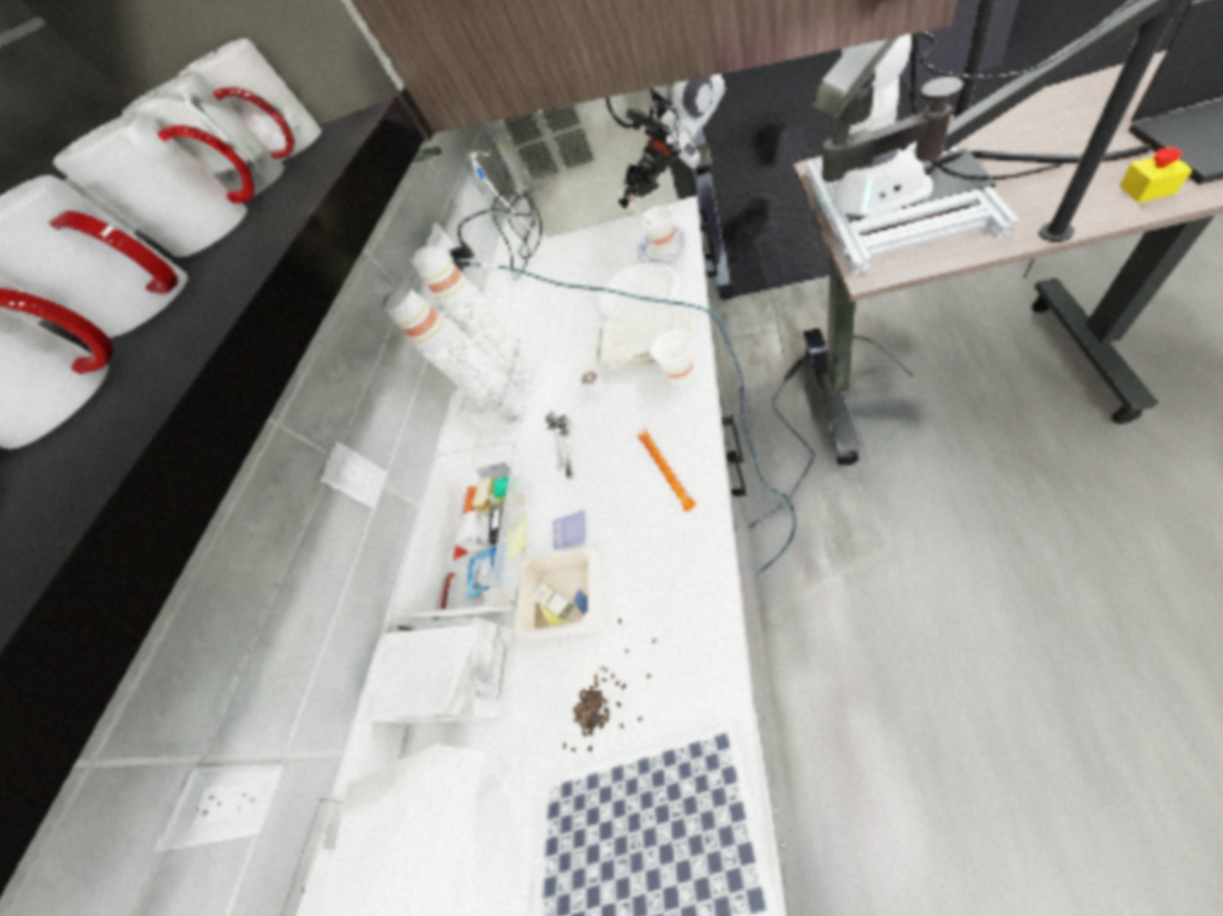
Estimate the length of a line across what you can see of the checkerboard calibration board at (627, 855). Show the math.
Actual size ≈ 30.5 cm
Opposite edges: (535, 880), (757, 821)
Apparent size = √((757 − 535)² + (880 − 821)²) = 230 px
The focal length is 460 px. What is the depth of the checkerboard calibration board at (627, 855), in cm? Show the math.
Depth = focal length × actual size / apparent size = 460 × 30.5 / 230 = 61.0 cm
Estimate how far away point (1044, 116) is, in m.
1.194
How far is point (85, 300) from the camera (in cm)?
36.1
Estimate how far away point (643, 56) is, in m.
0.478
